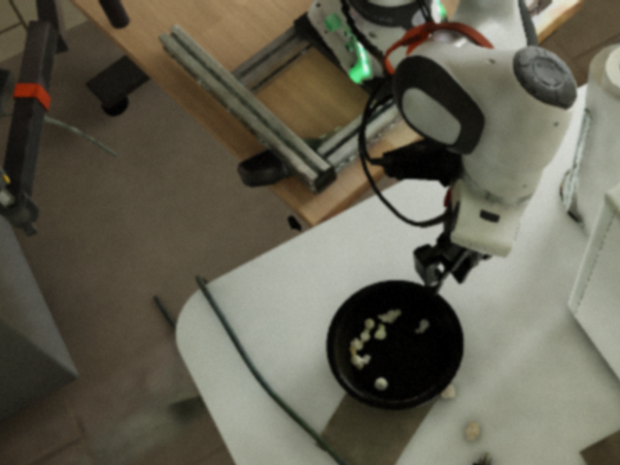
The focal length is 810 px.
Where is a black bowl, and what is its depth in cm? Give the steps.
Position in the image: (397, 354)
Edge pixels: (325, 345), (463, 345)
Size in the image = 463 - 325 = 138 px
Physical size ≈ 18.0 cm
Distance from the camera = focal length * physical size / size in the image = 810 * 18.0 / 138 = 105.7 cm
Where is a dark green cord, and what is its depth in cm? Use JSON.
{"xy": [336, 455], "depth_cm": 102.1}
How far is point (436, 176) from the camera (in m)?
0.897
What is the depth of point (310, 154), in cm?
119.8
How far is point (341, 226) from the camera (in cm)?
119.4
